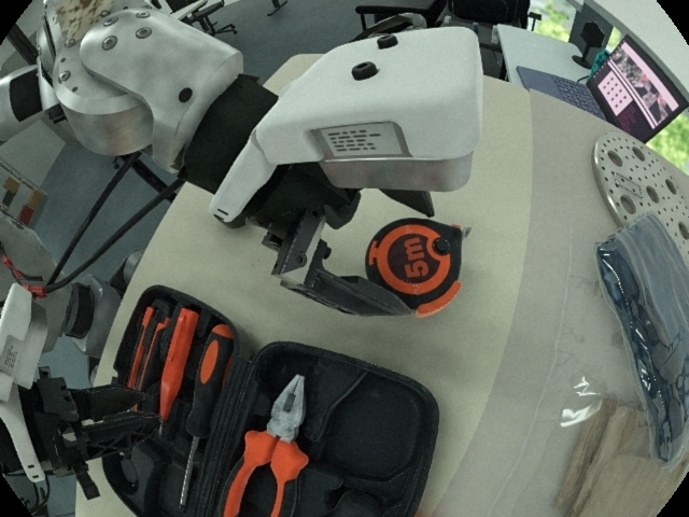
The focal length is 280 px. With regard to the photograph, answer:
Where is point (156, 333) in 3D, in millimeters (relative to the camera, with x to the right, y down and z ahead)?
(-173, 69, 211)

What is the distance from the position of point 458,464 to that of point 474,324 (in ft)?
0.361

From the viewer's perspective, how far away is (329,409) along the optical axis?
0.172 m

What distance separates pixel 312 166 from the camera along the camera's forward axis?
0.090 metres

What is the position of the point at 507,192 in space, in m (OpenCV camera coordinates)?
(0.155, -0.063, 0.229)

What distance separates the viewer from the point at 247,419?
6.64 inches

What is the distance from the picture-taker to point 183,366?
0.199 m

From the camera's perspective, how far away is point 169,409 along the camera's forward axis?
0.187 metres

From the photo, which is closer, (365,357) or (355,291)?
(355,291)

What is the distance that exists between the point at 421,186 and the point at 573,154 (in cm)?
31.6

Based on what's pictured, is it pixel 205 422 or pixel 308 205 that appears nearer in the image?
pixel 308 205

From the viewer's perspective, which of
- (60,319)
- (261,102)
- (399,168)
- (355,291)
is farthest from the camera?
(60,319)

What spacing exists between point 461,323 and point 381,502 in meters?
0.150

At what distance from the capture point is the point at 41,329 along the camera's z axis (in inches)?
3.04

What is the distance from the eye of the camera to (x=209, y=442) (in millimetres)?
162

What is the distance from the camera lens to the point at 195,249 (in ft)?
0.880

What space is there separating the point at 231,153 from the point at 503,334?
8.34 inches
